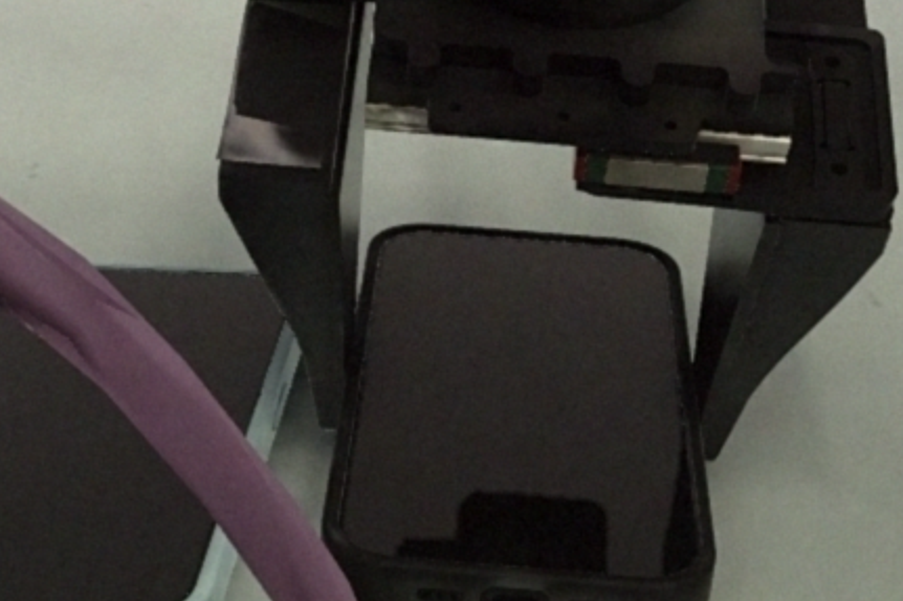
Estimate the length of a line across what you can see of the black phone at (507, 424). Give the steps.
Physical span ≈ 7.5 cm
Endpoints: (339, 411), (701, 441)
Span in pixels = √((701 − 339)² + (441 − 411)²) = 363 px
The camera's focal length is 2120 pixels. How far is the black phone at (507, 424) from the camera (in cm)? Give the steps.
Depth = focal length × physical span / span in pixels = 2120 × 7.5 / 363 = 43.8 cm
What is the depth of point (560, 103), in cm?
39.5
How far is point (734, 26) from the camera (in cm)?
40.2
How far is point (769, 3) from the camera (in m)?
0.443
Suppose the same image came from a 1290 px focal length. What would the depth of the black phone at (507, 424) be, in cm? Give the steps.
Depth = focal length × physical span / span in pixels = 1290 × 7.5 / 363 = 26.7 cm
